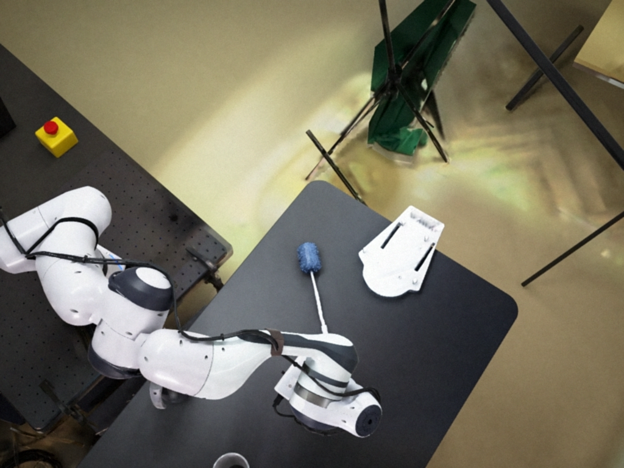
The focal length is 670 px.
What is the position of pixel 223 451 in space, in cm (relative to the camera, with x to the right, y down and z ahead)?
(-21.6, 52.9, 162.7)

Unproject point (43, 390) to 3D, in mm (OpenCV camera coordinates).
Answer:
(-658, 385, 1636)

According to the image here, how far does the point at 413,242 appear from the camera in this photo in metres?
1.844

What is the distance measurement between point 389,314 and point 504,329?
0.305 metres

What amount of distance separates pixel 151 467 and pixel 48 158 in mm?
933

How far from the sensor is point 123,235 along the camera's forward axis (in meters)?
1.827

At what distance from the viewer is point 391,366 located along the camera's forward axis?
171.8 cm

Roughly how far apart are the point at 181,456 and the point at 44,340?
46.0cm

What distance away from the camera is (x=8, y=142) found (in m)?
1.970

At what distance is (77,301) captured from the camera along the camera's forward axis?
3.862ft

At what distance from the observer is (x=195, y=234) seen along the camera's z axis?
1.829 meters

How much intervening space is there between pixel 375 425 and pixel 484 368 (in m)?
0.507

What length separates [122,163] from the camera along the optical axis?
192.6 centimetres

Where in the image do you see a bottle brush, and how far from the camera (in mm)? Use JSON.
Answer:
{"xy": [309, 255], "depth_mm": 1793}

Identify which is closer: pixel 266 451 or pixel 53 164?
pixel 266 451

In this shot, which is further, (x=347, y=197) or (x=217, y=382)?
(x=347, y=197)

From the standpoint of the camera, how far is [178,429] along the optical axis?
5.406 feet

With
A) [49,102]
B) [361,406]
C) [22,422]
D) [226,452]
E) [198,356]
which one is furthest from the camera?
[22,422]
